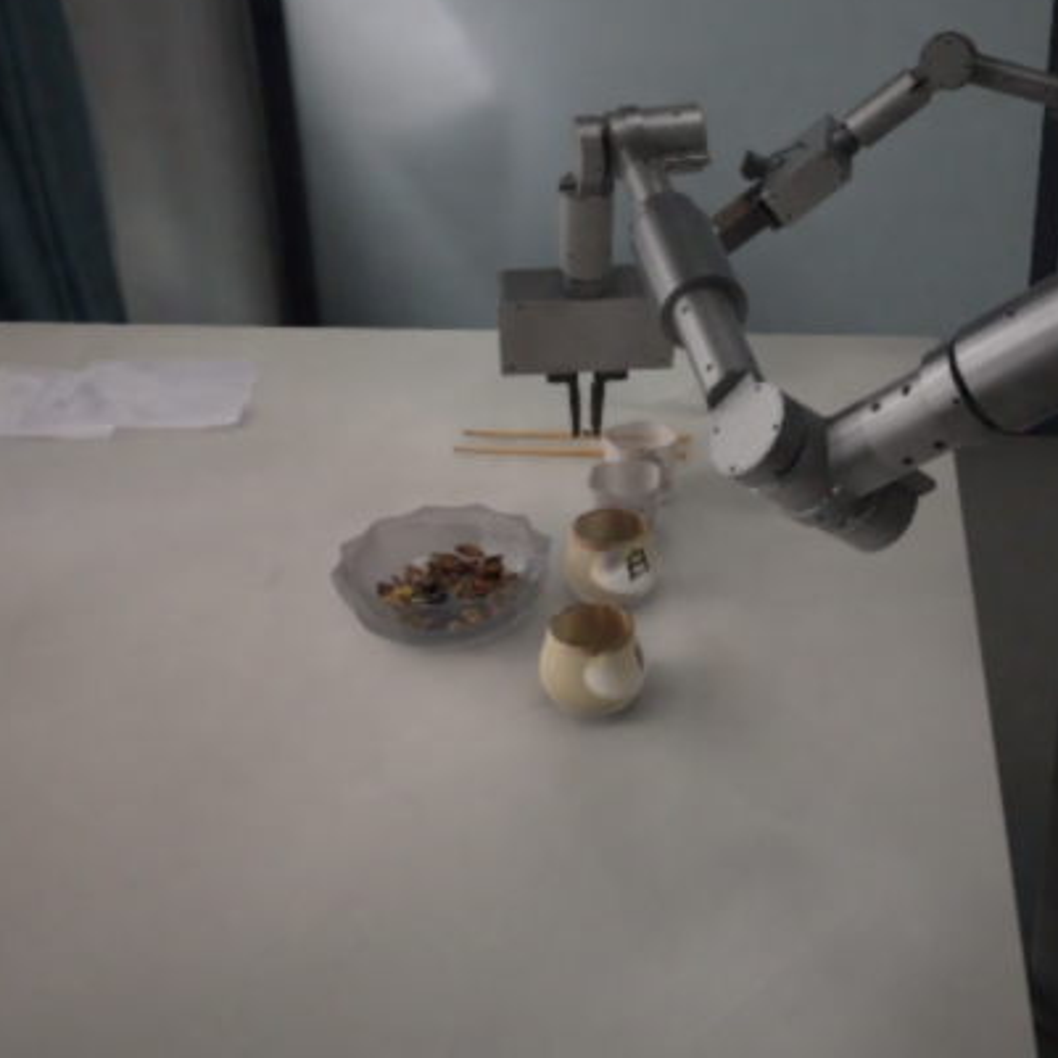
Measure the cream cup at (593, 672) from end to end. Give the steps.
Actual size ≈ 8.9 cm
Opposite edges: (593, 602), (593, 714)
Size in pixels = 714 − 602 = 112 px
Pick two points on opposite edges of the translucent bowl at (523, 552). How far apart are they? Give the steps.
Actual size ≈ 17.5 cm
Opposite edges: (334, 583), (548, 571)
Size in pixels = √((548 − 334)² + (583 − 571)²) = 214 px
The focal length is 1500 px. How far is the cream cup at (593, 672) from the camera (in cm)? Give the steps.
Depth = focal length × actual size ÷ size in pixels = 1500 × 8.9 ÷ 112 = 119.2 cm
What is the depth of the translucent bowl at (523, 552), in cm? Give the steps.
Depth = focal length × actual size ÷ size in pixels = 1500 × 17.5 ÷ 214 = 122.7 cm
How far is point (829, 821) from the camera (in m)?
1.014
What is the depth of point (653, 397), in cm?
165.4
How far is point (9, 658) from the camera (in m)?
1.242
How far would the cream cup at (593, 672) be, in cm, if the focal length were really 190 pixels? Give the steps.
Depth = focal length × actual size ÷ size in pixels = 190 × 8.9 ÷ 112 = 15.1 cm
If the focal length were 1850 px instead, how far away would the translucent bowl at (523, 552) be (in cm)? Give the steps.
Depth = focal length × actual size ÷ size in pixels = 1850 × 17.5 ÷ 214 = 151.3 cm
